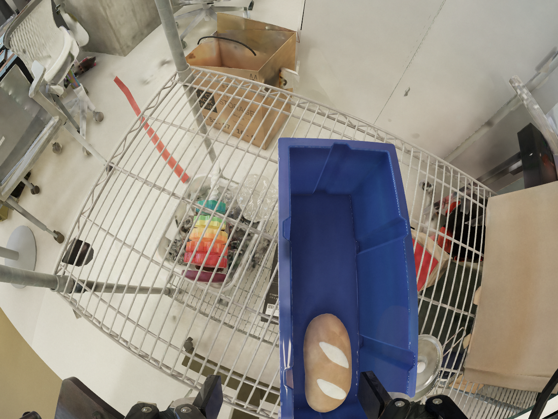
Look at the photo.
Measured from the camera, the farther of pixel (434, 276) and pixel (14, 268) is pixel (434, 276).
Measured in 3D, the distance from pixel (303, 305) to the white chair @ (49, 39) is 63 inches.
In this image, the depth of the white chair @ (49, 39) is roughly 27 inches.
From where the picture was taken, the grey chair @ (25, 125) is about 24 inches away.
